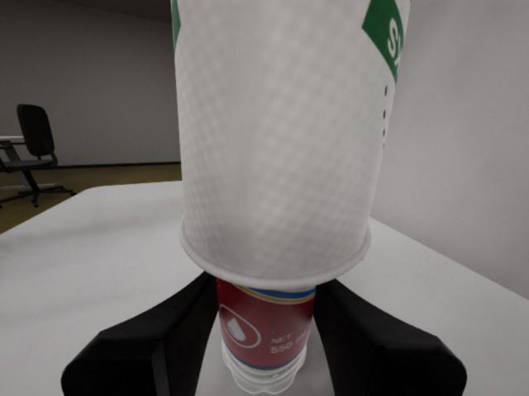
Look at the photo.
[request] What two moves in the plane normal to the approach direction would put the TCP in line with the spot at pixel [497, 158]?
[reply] 0.257 m to the right; 0.080 m up.
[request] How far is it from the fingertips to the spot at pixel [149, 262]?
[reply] 0.169 m.
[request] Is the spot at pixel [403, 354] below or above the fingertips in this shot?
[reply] Below.
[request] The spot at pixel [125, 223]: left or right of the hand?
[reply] Left.
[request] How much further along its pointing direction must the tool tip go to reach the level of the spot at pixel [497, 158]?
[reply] 0.084 m.
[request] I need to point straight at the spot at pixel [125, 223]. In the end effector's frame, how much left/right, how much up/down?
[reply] 0.241 m to the left; 0.026 m down.
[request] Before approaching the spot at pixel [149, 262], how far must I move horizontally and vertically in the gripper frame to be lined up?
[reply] 0.142 m to the left; 0.045 m down.
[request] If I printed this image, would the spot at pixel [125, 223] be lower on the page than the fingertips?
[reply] No.
